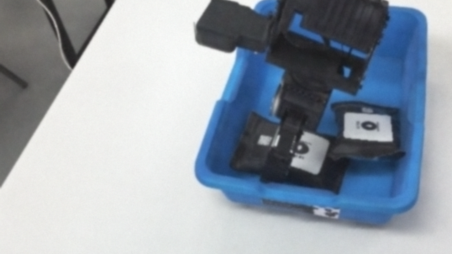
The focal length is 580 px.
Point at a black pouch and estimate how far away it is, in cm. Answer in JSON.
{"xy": [365, 132], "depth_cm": 67.0}
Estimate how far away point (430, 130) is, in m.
0.734
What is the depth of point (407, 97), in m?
0.722
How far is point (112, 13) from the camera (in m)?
0.965
